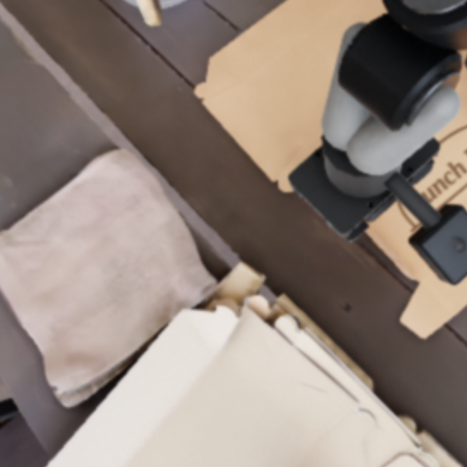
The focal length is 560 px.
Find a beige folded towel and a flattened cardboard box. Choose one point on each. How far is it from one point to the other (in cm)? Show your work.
Beige folded towel: pixel (103, 253), depth ≈ 54.3 cm
Flattened cardboard box: pixel (385, 433), depth ≈ 43.9 cm
Gap across the image ≈ 27.4 cm
Depth gap = 54.3 − 43.9 = 10.4 cm
Straight-line distance = √(gap across the image² + depth gap²) = √(27.4² + 10.4²) = 29.3 cm
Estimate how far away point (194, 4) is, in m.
0.658
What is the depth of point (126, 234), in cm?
54.7
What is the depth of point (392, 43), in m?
0.319
